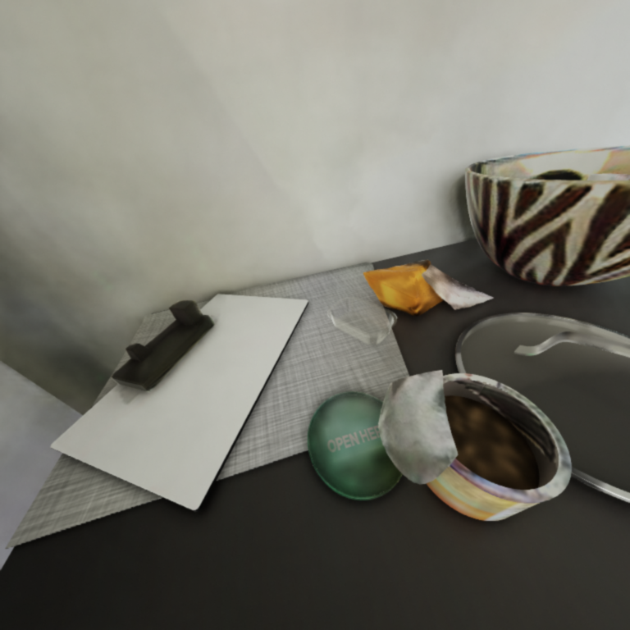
Q: distance from camera to the white board at column 183, row 440 in centimeters? Reply in plain English.
A: It's roughly 22.2 cm from the lens.
Q: distance from camera to the clear cup at column 348, row 317 in centimeters? Reply in plain English.
A: It's roughly 34.9 cm from the lens.
Q: distance from camera to the spot at column 154, row 605 in centimeters? Reply in plain English.
A: It's roughly 14.6 cm from the lens.
Q: distance from camera to the spot at column 586, row 93 in centimeters? Reply in plain English.
A: It's roughly 39.8 cm from the lens.
Q: distance from camera to the spot at column 408, row 572 in centimeters? Reply in plain English.
A: It's roughly 14.4 cm from the lens.
Q: distance from camera to the spot at column 180, row 295 in centimeters? Reply in plain English.
A: It's roughly 44.3 cm from the lens.
Q: quick q: the spot at column 335, row 169 under 90 cm from the cam?
A: Yes
